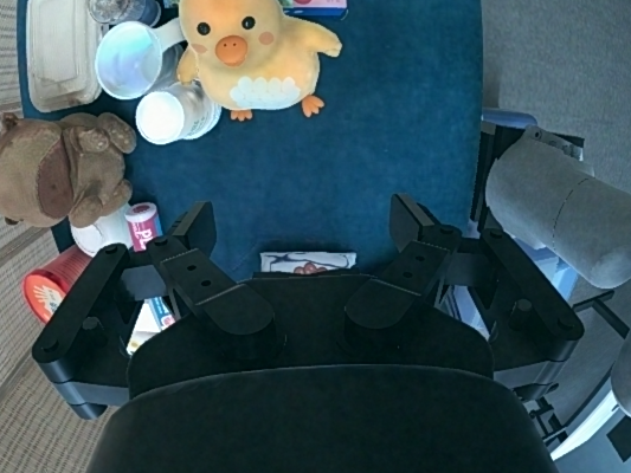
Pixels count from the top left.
Along the direction of approach, how far does the yellow plush toy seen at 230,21 lie ahead of the tips? Report lengths in mm. Use a full sentence. Answer: Along the gripper's pointing direction, the yellow plush toy lies ahead of the fingertips by 125 mm.
Along the direction of approach, how far does pixel 520,181 lie ahead of the tips? Report lengths in mm. Use a full sentence. Answer: Along the gripper's pointing direction, pixel 520,181 lies ahead of the fingertips by 187 mm.
Along the direction of approach, how far does the brown capybara plush seen at 42,157 lie ahead of the tips? Report lengths in mm. Use a full sentence. Answer: Along the gripper's pointing direction, the brown capybara plush seen at 42,157 lies ahead of the fingertips by 72 mm.
